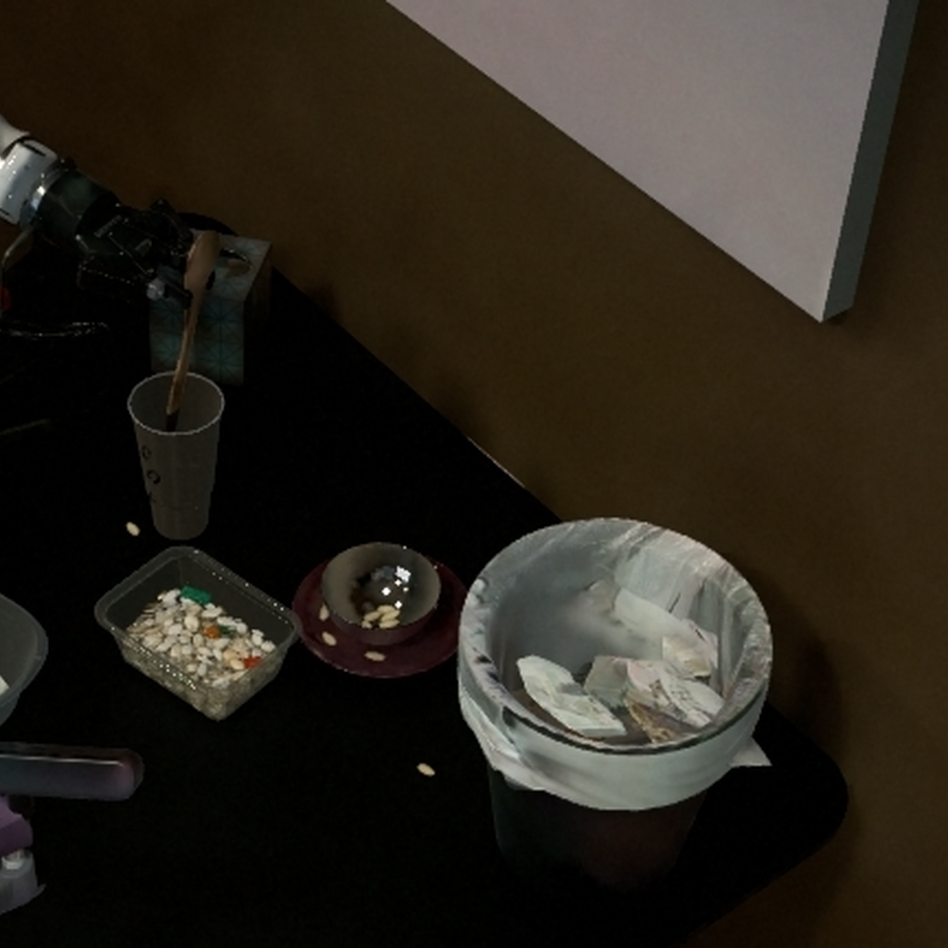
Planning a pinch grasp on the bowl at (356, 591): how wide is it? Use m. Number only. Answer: 0.12
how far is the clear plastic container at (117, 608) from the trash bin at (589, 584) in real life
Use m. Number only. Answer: 0.50
